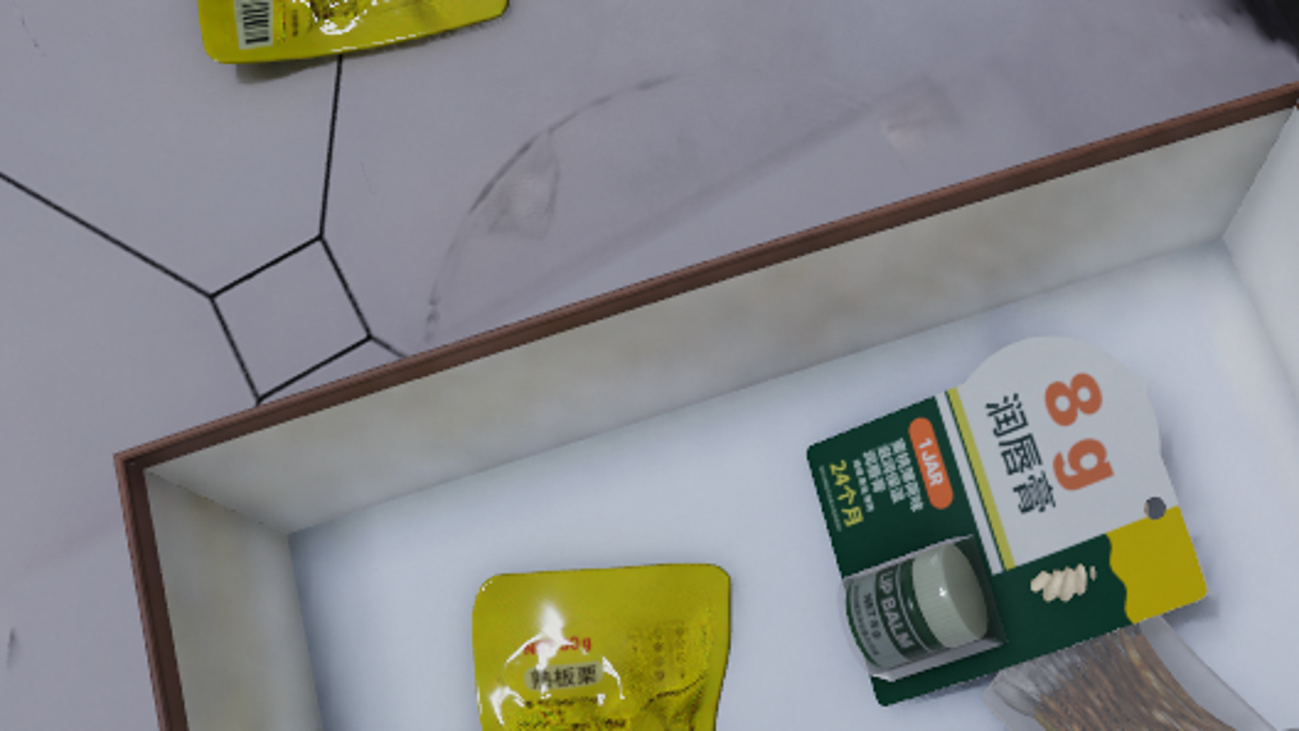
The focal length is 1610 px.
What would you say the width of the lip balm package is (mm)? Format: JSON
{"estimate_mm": 110}

